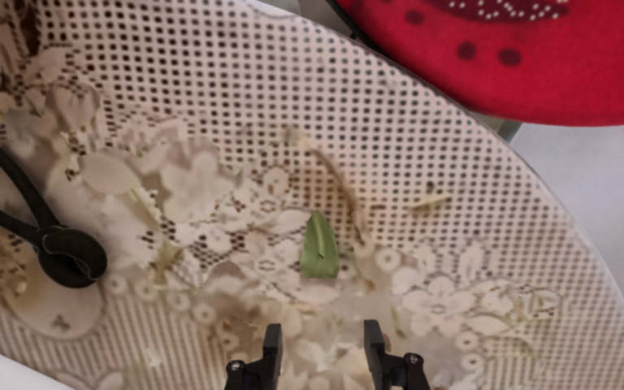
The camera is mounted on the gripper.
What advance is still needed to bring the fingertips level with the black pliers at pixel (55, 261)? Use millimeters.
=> 63 mm
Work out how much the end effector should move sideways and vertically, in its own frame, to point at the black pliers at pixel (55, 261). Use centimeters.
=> 19.9 cm left / 1.6 cm up
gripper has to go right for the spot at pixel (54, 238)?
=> no
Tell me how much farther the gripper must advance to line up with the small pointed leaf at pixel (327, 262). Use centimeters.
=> 7.7 cm
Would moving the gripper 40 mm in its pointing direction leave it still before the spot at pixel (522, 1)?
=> yes
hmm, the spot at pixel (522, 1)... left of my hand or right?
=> right
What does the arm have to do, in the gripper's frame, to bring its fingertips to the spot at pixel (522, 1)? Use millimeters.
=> 135 mm right / 197 mm up / 83 mm forward
